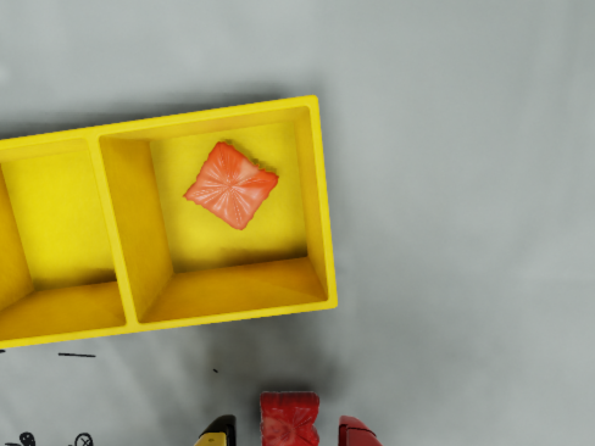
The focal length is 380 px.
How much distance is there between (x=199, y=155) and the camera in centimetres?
11.7

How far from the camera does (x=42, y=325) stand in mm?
89

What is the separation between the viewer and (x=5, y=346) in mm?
83

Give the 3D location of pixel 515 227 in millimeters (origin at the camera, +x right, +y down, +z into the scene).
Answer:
(71, 2, 134)

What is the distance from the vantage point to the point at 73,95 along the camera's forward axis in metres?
0.11

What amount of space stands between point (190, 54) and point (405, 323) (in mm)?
115

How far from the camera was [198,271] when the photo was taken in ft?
0.41

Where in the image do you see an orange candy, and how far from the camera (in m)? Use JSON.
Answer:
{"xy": [235, 198], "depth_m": 0.111}

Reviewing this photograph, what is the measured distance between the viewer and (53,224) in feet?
0.38

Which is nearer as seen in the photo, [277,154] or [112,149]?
[112,149]

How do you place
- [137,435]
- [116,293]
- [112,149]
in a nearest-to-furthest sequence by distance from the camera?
[112,149]
[116,293]
[137,435]

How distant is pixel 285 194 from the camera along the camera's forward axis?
122mm

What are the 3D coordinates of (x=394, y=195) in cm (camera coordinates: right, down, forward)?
(3.1, -0.9, 12.8)

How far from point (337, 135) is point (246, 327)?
7.2 cm

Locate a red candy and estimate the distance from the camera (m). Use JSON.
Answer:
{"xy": [283, 408], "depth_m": 0.128}

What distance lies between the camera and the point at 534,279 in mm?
139

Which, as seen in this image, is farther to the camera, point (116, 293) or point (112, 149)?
point (116, 293)

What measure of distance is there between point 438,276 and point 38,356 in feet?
0.48
